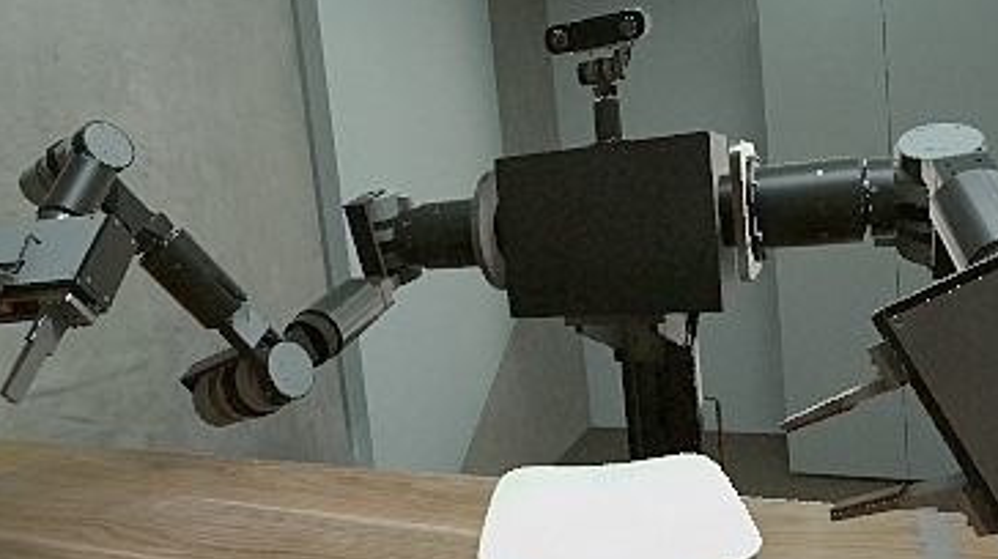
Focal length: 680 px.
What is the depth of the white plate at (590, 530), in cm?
53.7
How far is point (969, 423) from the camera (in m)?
0.349
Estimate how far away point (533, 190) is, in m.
1.030
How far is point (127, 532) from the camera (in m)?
0.659
